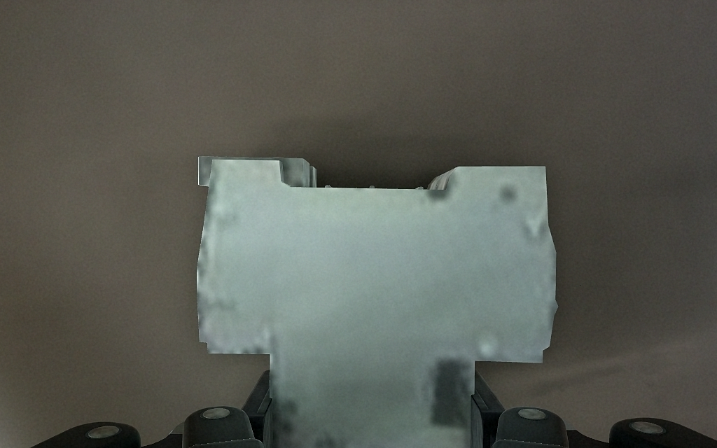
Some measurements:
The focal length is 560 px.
How much further from the lens than the white circuit breaker at (x=373, y=302) is the point at (x=202, y=4)?
a) 4 centimetres
b) 6 centimetres
Answer:
a
how far away is the point at (x=202, y=4) from the white circuit breaker at (x=373, y=302)
a) 4 centimetres
b) 10 centimetres
c) 16 centimetres
d) 6 centimetres
Answer:
b
For this image, determine the depth of the point at (x=38, y=195).
a) 133 centimetres
b) 16 centimetres
c) 66 centimetres
d) 33 centimetres
Answer:
b
Along the viewing direction, how far away is the point at (x=58, y=414)?
a) 53 centimetres
b) 29 centimetres
c) 16 centimetres
d) 9 centimetres
Answer:
c
dist the point at (x=694, y=252) to the point at (x=28, y=281)?
a) 12 centimetres
b) 31 centimetres
c) 19 centimetres
d) 49 centimetres
Answer:
c
The point at (x=28, y=281) is how far from the camera?
a) 16 centimetres
b) 9 centimetres
Answer:
a
I'd like the distance from the camera to the point at (x=500, y=92).
a) 29 centimetres
b) 16 centimetres
Answer:
b
